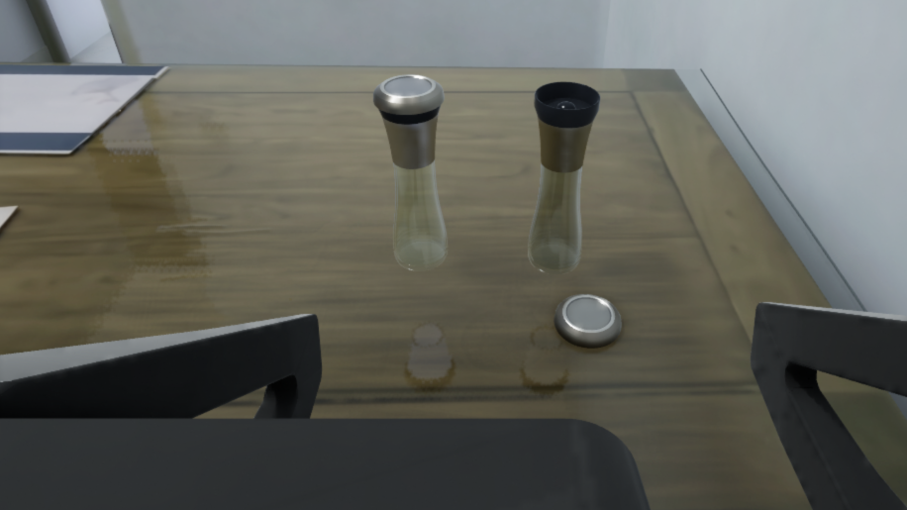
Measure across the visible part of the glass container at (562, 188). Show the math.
Physical size ≈ 19.6 cm
Opposite edges: (559, 274), (567, 82)
Apparent size = √((567 - 559)² + (274 - 82)²) = 192 px
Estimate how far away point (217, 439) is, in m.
0.044
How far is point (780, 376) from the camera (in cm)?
11.2
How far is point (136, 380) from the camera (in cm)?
6.7
